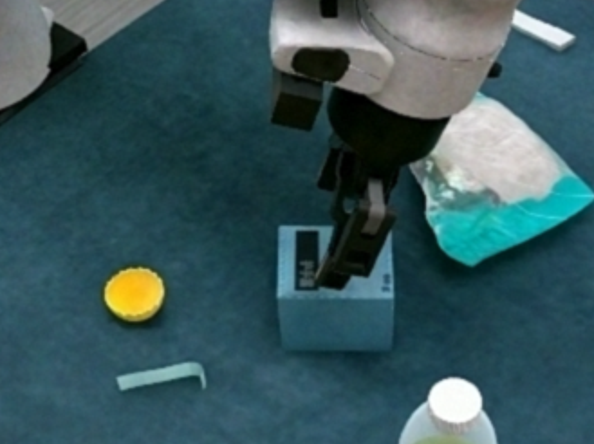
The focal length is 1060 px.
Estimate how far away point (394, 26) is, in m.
0.574
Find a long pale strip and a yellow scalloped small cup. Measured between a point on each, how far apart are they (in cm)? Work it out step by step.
Long pale strip: at (152, 376), depth ≈ 81.3 cm
Yellow scalloped small cup: at (134, 291), depth ≈ 86.8 cm
Difference in the image plane ≈ 6.9 cm
Depth difference = 86.8 - 81.3 = 5.5 cm
Distance = √(difference in the image plane² + depth difference²) = √(6.9² + 5.5²) = 8.8 cm
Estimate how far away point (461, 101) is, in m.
0.613
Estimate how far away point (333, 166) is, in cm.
77.2
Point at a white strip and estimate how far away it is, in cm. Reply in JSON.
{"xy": [555, 40], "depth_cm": 100.7}
